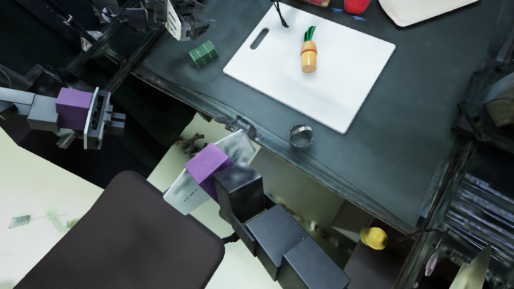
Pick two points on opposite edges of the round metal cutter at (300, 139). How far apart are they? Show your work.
Real span ≈ 6.3 cm
Endpoints: (300, 123), (300, 151)
Apparent span = 151 − 123 = 28 px
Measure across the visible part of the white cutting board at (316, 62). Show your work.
Real span ≈ 36.0 cm
Endpoints: (253, 30), (370, 90)
Apparent span = √((370 − 253)² + (90 − 30)²) = 131 px
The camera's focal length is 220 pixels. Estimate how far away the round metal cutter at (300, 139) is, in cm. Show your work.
Distance from the camera = focal length × real span / apparent span = 220 × 6.3 / 28 = 49.5 cm
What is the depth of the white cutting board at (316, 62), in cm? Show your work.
Distance from the camera = focal length × real span / apparent span = 220 × 36.0 / 131 = 60.5 cm
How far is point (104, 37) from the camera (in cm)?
72.9
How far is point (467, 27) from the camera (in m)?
0.56
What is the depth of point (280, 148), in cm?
53.8
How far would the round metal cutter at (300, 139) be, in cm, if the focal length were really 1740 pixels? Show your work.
Distance from the camera = focal length × real span / apparent span = 1740 × 6.3 / 28 = 391.5 cm
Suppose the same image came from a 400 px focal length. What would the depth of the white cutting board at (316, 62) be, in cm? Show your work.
Distance from the camera = focal length × real span / apparent span = 400 × 36.0 / 131 = 109.9 cm
